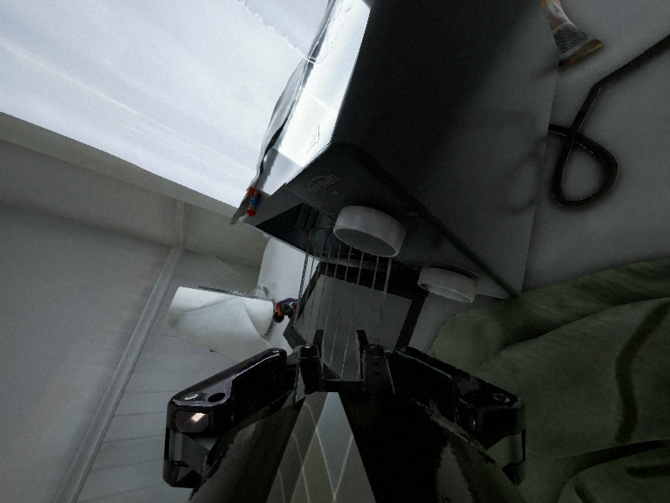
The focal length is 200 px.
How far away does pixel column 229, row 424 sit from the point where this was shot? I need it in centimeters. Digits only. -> 7.6
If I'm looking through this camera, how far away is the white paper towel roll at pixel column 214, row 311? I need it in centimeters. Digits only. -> 57.5
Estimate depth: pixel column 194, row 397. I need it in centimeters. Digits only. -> 7.7
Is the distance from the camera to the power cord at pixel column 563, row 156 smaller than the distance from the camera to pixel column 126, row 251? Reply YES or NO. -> YES
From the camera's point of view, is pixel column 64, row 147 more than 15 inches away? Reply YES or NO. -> YES
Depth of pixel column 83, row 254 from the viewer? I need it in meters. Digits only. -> 1.066
